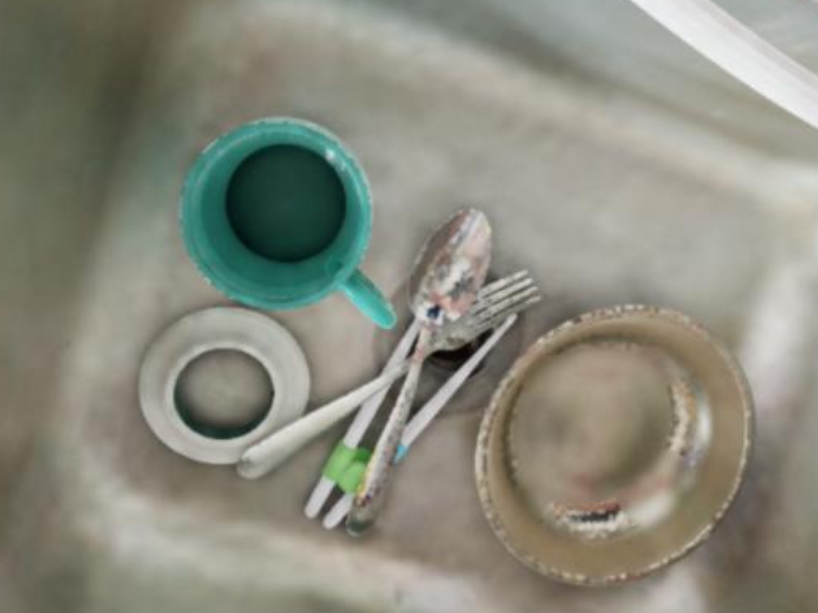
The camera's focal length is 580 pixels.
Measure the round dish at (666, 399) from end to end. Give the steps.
True size ≈ 16.2 cm
Opposite edges: (509, 552), (722, 339)
Size in pixels = √((722 − 509)² + (552 − 339)²) = 301 px
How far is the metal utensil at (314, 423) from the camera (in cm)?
30.8
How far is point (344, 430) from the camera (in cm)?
33.0
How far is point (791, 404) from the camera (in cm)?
33.6
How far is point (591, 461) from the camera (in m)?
0.35
